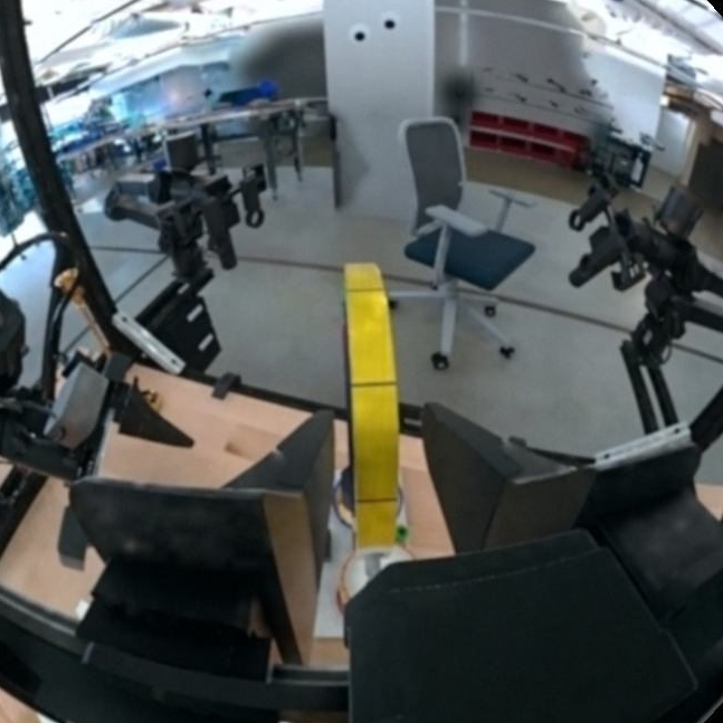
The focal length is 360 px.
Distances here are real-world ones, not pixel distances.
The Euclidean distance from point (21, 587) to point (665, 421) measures 97.6 cm.
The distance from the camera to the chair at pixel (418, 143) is 130.5 cm.
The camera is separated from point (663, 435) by 33.3 cm.
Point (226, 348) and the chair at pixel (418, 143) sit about 136.8 cm from each other.
